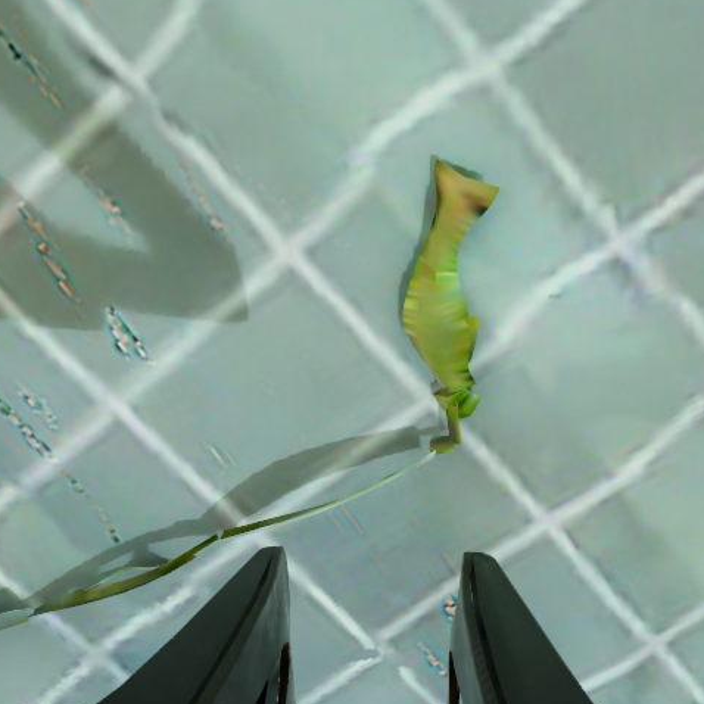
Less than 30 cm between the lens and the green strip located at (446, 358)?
yep
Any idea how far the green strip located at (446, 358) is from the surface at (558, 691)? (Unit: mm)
It's about 73 mm.
